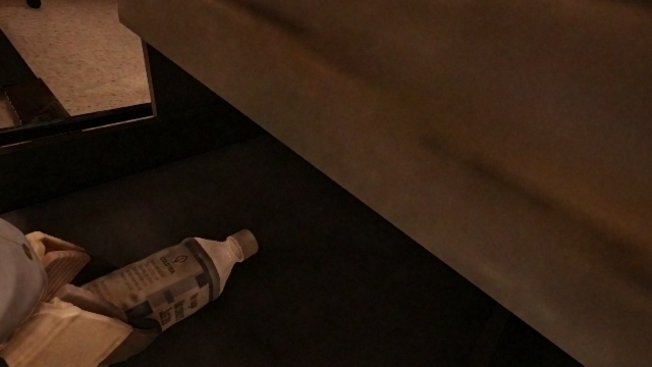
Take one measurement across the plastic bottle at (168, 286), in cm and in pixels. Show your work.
Physical size ≈ 6.5 cm
Opposite edges: (153, 253), (182, 318)
Apparent size = sqrt((182 - 153)^2 + (318 - 253)^2) = 71 px
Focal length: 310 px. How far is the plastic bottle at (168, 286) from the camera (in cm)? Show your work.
Distance = focal length * physical size / apparent size = 310 * 6.5 / 71 = 28.4 cm
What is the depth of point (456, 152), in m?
0.154
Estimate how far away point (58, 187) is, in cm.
40.3
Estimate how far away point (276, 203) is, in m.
0.482
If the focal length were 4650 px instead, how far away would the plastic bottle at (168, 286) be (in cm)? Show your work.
Distance = focal length * physical size / apparent size = 4650 * 6.5 / 71 = 425.7 cm
